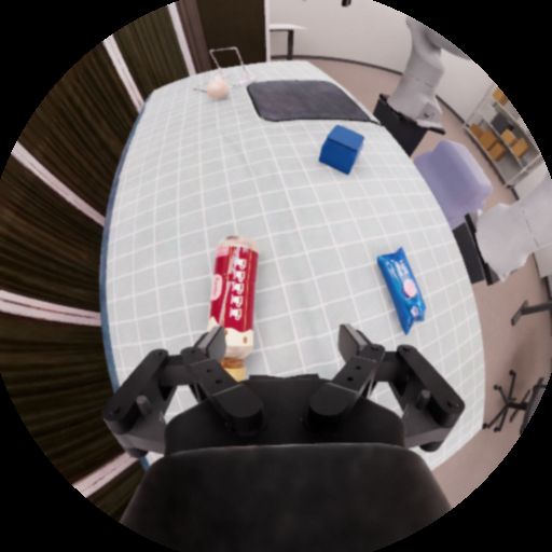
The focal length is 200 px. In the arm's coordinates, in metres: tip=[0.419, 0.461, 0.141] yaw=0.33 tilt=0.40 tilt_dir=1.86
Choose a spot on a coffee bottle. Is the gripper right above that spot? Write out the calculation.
Coffee bottle: at (235, 298)
Where the gripper would land: (279, 331)
Gap right in the picture ≈ -0.047 m
Gap up in the picture ≈ 0.037 m
Picture right, in the arm's axes = (cos(yaw), sin(yaw)) = (cos(0.33), sin(0.33)) = (0.946, 0.324)
Picture up, in the arm's axes = (-sin(yaw), cos(yaw)) = (-0.324, 0.946)
Move = gap right · picture right + gap up · picture up = -0.047 · (0.946, 0.324) + 0.037 · (-0.324, 0.946) = (-0.056, 0.020) m
Target = tip + move = (0.419, 0.461) + (-0.056, 0.020) = (0.363, 0.481) m
Distance to move = √((-0.056)² + 0.020²) = 0.059 m
Lined up (within 0.02 m)? 0.059 ≥ 0.02, so no
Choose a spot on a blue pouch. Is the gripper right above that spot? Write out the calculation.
Blue pouch: at (396, 278)
Where the gripper would land: (279, 331)
Gap right in the picture ≈ 0.161 m
Gap up in the picture ≈ 0.061 m
Picture right, in the arm's axes = (cos(yaw), sin(yaw)) = (cos(0.33), sin(0.33)) = (0.946, 0.324)
Picture up, in the arm's axes = (-sin(yaw), cos(yaw)) = (-0.324, 0.946)
Move = gap right · picture right + gap up · picture up = 0.161 · (0.946, 0.324) + 0.061 · (-0.324, 0.946) = (0.133, 0.110) m
Target = tip + move = (0.419, 0.461) + (0.133, 0.110) = (0.552, 0.571) m
Distance to move = √(0.133² + 0.110²) = 0.173 m
Lined up (within 0.02 m)? 0.173 ≥ 0.02, so no
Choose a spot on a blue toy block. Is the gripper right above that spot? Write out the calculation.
Blue toy block: at (343, 152)
Where the gripper would land: (279, 331)
Gap right in the picture ≈ 0.111 m
Gap up in the picture ≈ 0.274 m
Picture right, in the arm's axes = (cos(yaw), sin(yaw)) = (cos(0.33), sin(0.33)) = (0.946, 0.324)
Picture up, in the arm's axes = (-sin(yaw), cos(yaw)) = (-0.324, 0.946)
Move = gap right · picture right + gap up · picture up = 0.111 · (0.946, 0.324) + 0.274 · (-0.324, 0.946) = (0.016, 0.295) m
Target = tip + move = (0.419, 0.461) + (0.016, 0.295) = (0.435, 0.756) m
Distance to move = √(0.016² + 0.295²) = 0.295 m
Lined up (within 0.02 m)? 0.295 ≥ 0.02, so no
